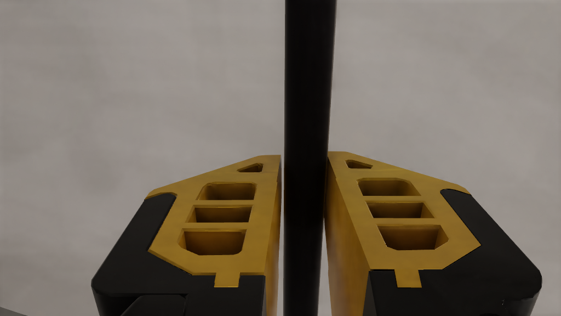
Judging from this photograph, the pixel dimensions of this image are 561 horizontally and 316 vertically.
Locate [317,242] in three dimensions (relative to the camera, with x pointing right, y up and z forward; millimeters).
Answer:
(9, -21, 162)

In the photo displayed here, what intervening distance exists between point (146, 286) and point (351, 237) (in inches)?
1.52

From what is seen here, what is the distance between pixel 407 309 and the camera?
91mm

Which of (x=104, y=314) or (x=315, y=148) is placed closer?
(x=104, y=314)

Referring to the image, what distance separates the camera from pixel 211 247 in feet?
0.38

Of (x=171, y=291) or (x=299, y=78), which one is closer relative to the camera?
(x=171, y=291)

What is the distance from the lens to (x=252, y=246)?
4.13 inches

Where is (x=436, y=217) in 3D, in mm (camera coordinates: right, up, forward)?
(28, -11, 115)

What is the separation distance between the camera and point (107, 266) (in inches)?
3.88

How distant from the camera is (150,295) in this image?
0.295 feet

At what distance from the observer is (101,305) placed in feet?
0.31

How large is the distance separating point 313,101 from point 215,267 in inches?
1.89

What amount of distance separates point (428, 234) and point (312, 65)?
4.0cm

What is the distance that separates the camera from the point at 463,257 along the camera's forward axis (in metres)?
0.10

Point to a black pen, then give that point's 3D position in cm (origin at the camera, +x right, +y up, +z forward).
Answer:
(317, 70), at (0.7, 1.7, 12.9)

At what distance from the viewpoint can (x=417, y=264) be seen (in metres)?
0.10

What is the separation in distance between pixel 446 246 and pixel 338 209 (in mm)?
30
